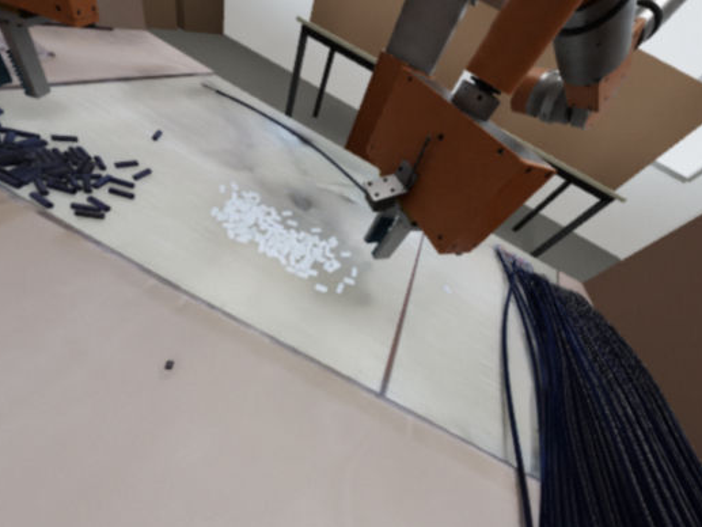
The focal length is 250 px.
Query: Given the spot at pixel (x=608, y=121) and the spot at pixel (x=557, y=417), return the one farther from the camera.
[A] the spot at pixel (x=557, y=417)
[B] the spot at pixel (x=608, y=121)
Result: [B]
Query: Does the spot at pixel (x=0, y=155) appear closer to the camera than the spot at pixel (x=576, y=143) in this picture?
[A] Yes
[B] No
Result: [A]
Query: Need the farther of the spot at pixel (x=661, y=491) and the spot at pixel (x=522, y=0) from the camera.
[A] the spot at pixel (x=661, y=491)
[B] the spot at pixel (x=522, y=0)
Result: [A]
